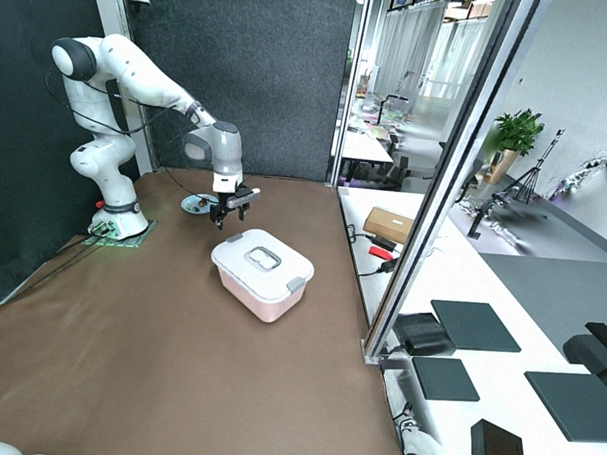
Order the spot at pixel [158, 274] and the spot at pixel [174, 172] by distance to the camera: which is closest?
The spot at pixel [158, 274]
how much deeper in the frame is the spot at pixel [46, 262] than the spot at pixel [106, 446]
~16.2 inches
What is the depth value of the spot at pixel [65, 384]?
~27.4 inches
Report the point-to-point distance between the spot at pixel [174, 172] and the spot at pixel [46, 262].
~34.3 inches
